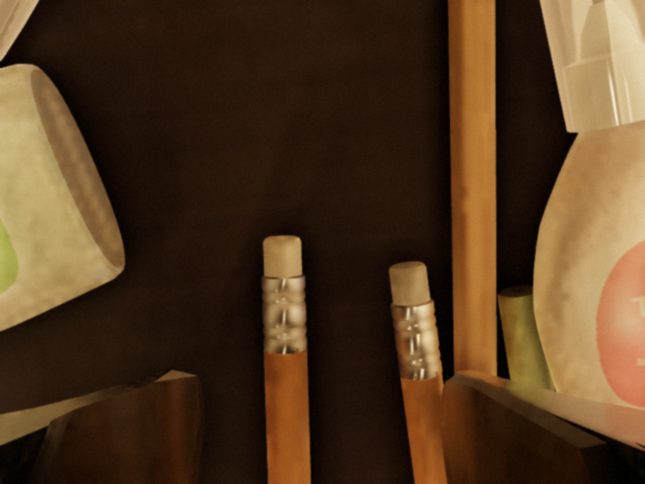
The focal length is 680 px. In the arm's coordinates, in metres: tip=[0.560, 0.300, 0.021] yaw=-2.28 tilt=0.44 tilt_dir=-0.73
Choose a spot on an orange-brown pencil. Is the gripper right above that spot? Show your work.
Orange-brown pencil: at (482, 318)
Spot straight below the gripper: (316, 334)
Offset right in the picture ≈ 0.028 m
Offset up in the picture ≈ 0.004 m
Picture right, in the arm's axes = (cos(yaw), sin(yaw)) = (cos(-2.28), sin(-2.28)) = (-0.651, -0.759)
Picture up, in the arm's axes = (-sin(yaw), cos(yaw)) = (0.759, -0.651)
Move = offset right · picture right + offset up · picture up = 0.028 · (-0.651, -0.759) + 0.004 · (0.759, -0.651) = (-0.015, -0.024) m
New position = tip + move = (0.560, 0.300) + (-0.015, -0.024) = (0.545, 0.276) m
Distance to move = √((-0.015)² + (-0.024)²) = 0.028 m
Lined up (within 0.02 m)? 0.028 ≥ 0.02, so no
